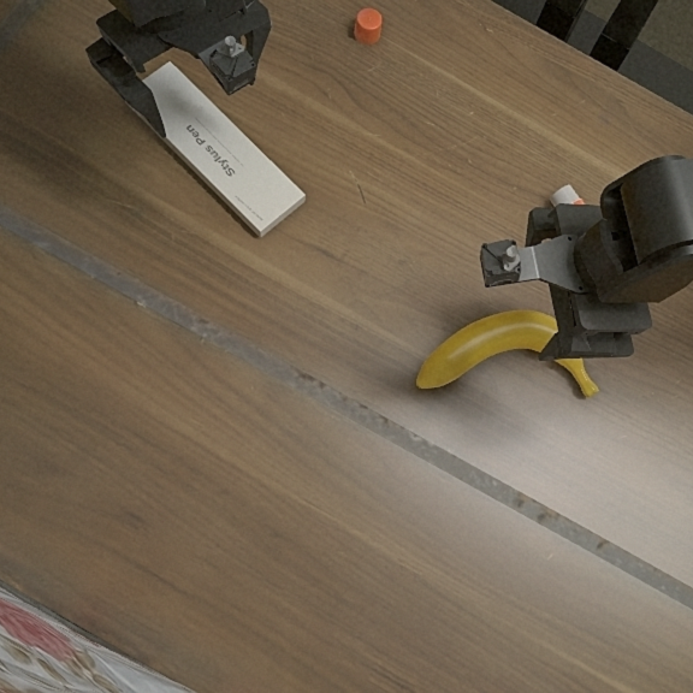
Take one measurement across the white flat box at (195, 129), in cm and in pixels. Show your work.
Real size ≈ 19.6 cm
Edge pixels: (144, 78), (283, 217)
Size in the image = √((283 − 144)² + (217 − 78)²) = 197 px
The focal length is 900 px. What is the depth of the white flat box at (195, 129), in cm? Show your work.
Depth = focal length × real size ÷ size in the image = 900 × 19.6 ÷ 197 = 89.5 cm
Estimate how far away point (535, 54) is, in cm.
96.0
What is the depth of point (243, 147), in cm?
86.2
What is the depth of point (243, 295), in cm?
83.3
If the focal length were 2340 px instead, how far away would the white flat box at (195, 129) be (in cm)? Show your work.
Depth = focal length × real size ÷ size in the image = 2340 × 19.6 ÷ 197 = 232.8 cm
